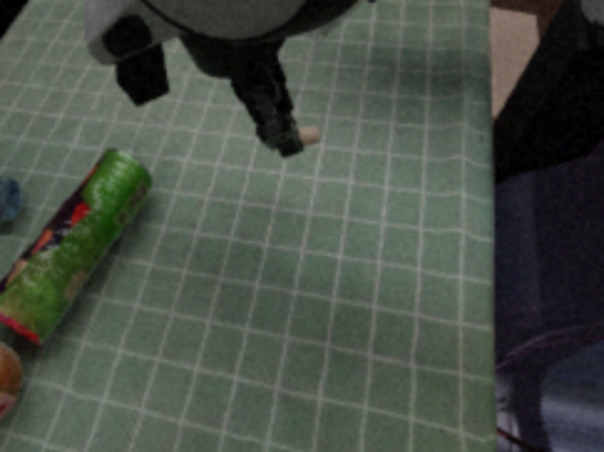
Q: From this vantage point, how far off is pixel (388, 194)? No need to be exact. Spell it out.
A: fifty-four centimetres
Q: Depth of pixel (356, 361) from the viewer? No need to be exact. Spell it out.
A: forty-four centimetres
Q: How far from the camera would you say the green chips can at (105, 194) is? No need to be exact. Spell it out.
A: forty-five centimetres
Q: Figure out whether pixel (379, 334) or pixel (600, 391) is nearer the camera.
A: pixel (379, 334)
Q: What's the depth of the clear plastic jar at (6, 398) in this frame? No need to be exact. Spell it out.
A: thirty-eight centimetres
Q: Where along the depth axis is pixel (336, 194), counting from the camera? No need to be exact. Spell it out.
A: fifty-four centimetres
Q: I'd like the distance from the camera to pixel (200, 353). No need to be exact. Spell it out.
A: forty-four centimetres
